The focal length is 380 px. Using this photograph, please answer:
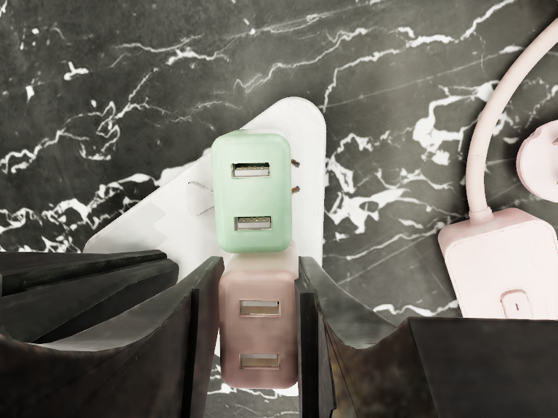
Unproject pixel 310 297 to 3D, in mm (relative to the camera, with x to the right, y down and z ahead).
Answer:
(9, 24, 103)

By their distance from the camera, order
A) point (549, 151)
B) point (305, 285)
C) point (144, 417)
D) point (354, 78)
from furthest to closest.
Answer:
point (354, 78), point (549, 151), point (305, 285), point (144, 417)

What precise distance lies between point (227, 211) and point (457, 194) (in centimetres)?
12.1

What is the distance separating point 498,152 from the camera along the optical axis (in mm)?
177

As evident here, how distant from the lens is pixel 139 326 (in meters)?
0.078

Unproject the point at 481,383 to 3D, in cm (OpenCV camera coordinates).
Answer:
(1.6, 1.4, 3.1)

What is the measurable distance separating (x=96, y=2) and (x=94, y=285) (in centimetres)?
15.5

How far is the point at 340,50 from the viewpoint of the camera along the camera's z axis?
0.181m

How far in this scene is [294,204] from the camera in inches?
6.74

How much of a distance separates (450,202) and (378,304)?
68mm

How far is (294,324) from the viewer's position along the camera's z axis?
118 mm

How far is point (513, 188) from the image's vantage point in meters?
0.179

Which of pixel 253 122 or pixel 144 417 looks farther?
pixel 253 122

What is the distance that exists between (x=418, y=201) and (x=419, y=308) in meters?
0.060

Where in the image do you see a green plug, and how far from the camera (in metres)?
(263, 161), 0.122 metres

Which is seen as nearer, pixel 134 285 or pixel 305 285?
pixel 305 285

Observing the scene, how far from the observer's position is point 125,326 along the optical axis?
0.078m

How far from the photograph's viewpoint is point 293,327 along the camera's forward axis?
0.387 ft
